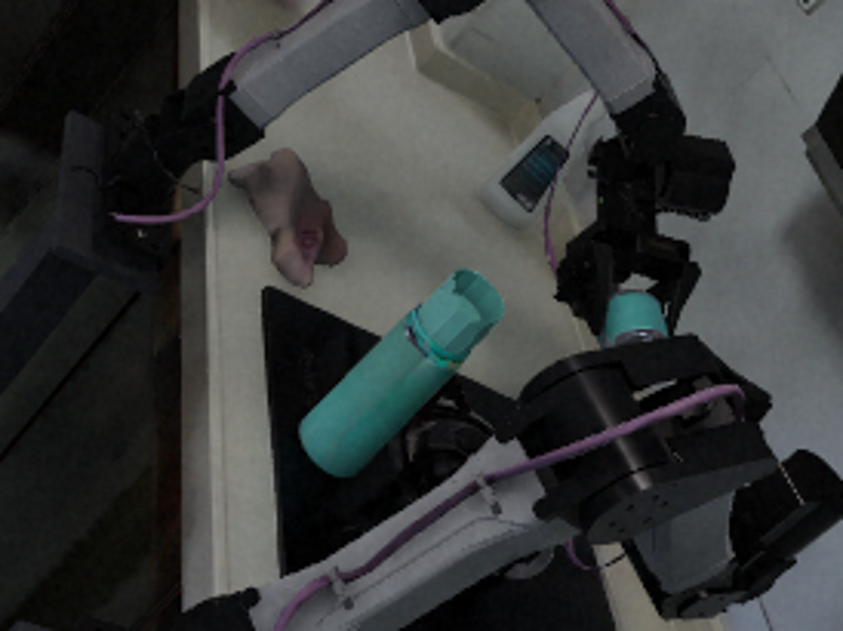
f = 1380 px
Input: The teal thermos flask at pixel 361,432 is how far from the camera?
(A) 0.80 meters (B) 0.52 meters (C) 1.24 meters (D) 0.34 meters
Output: C
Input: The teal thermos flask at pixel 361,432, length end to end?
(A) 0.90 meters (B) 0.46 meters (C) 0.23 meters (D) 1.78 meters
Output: C
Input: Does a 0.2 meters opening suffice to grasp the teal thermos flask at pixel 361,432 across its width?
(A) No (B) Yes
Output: B
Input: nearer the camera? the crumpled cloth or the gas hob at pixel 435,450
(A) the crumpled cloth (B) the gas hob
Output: B
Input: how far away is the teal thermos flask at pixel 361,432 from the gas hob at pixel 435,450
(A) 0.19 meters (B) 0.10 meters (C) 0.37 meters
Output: B
